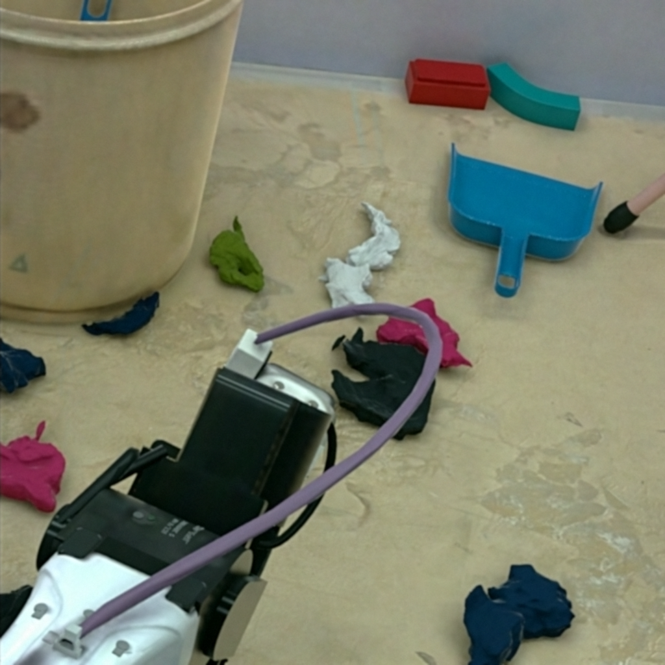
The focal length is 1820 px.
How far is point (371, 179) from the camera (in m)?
1.38
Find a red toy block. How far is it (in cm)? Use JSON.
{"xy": [465, 87], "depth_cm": 144.8}
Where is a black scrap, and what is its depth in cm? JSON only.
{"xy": [388, 367], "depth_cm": 121.8}
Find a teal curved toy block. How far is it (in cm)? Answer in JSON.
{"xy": [532, 108], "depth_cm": 145.6}
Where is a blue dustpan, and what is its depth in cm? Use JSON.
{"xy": [548, 205], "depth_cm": 138.8}
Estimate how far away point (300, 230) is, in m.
1.32
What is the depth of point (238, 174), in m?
1.35
